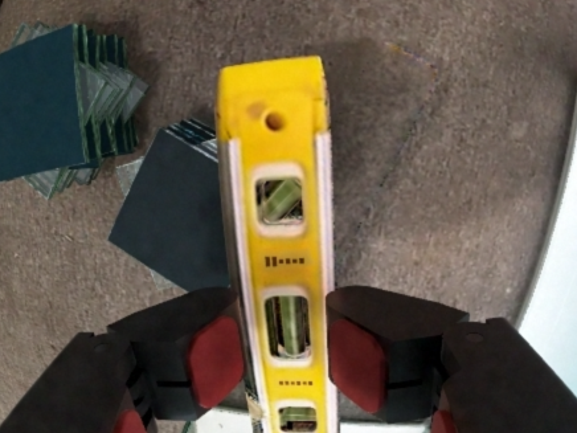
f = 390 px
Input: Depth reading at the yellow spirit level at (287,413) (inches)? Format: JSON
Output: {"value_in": 7.1}
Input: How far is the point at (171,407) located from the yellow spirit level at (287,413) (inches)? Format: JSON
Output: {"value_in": 2.8}
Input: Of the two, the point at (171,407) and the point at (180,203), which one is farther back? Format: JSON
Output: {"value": "point at (180,203)"}
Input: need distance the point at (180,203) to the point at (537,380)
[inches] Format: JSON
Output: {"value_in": 8.3}
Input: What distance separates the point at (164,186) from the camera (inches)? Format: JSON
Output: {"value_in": 9.2}
